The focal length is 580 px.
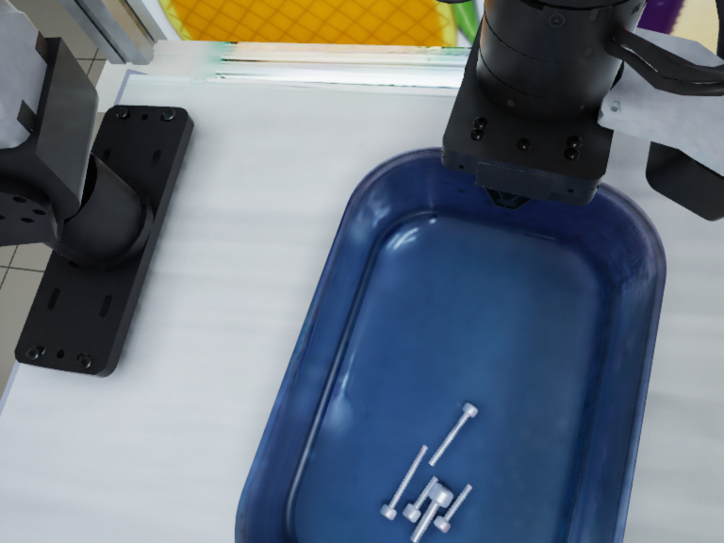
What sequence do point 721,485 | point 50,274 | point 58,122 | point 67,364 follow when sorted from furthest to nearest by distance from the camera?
1. point 50,274
2. point 67,364
3. point 721,485
4. point 58,122

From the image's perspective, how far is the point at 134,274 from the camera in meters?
0.381

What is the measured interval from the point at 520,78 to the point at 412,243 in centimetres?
15.6

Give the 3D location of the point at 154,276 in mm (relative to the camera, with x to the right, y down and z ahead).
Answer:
(-145, 4, 403)

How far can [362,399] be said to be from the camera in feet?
1.096

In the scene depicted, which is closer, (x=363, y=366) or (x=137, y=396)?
(x=363, y=366)

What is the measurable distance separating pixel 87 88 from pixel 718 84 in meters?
0.287

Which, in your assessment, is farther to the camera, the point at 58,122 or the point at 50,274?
the point at 50,274

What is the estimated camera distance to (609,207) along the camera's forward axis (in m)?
0.307

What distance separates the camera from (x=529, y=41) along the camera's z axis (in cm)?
20.5

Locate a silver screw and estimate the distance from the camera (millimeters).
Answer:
[439, 495], 300 millimeters

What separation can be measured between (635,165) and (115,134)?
0.363m

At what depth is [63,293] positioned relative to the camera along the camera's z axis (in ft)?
1.266

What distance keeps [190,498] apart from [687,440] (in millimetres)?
281

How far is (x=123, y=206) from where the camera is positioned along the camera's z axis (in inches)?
14.42

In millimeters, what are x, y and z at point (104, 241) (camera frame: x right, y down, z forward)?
(-162, -19, 363)

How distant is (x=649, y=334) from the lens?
10.68 inches

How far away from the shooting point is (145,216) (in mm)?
386
